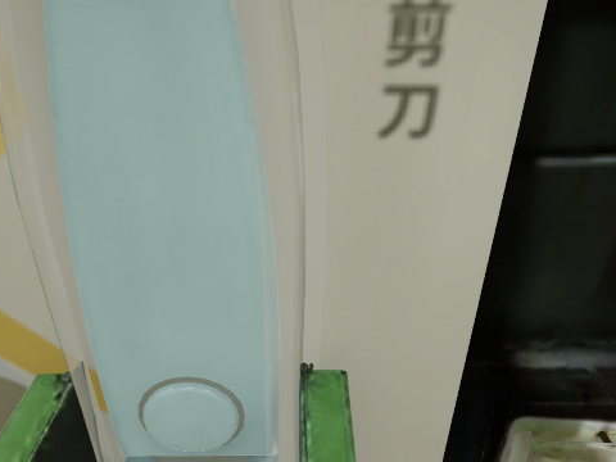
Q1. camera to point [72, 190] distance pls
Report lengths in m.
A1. 0.064 m

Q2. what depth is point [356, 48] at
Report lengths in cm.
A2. 6.3 cm

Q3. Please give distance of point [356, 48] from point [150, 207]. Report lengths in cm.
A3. 3.3 cm

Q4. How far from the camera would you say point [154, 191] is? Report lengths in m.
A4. 0.064 m

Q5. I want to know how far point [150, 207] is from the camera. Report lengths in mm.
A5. 65 mm

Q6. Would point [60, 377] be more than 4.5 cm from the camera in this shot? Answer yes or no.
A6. yes

